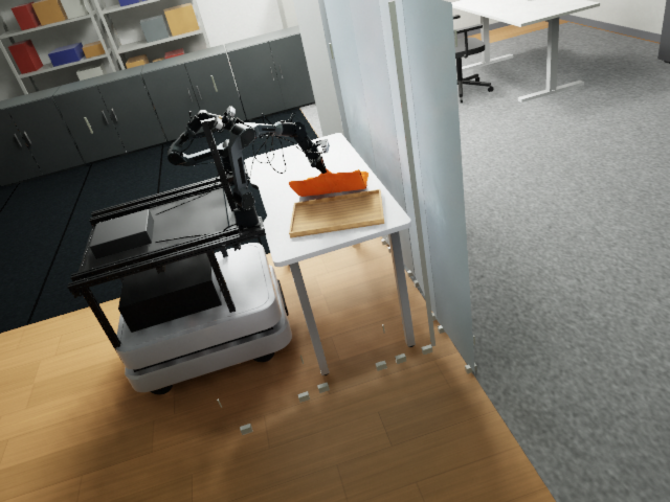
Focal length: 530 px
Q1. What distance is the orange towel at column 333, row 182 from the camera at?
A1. Approx. 2.42 metres.

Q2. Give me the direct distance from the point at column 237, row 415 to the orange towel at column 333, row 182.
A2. Approx. 1.19 metres.

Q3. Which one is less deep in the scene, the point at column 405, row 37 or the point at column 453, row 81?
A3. The point at column 453, row 81.

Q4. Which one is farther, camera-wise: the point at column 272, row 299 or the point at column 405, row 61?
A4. The point at column 272, row 299.

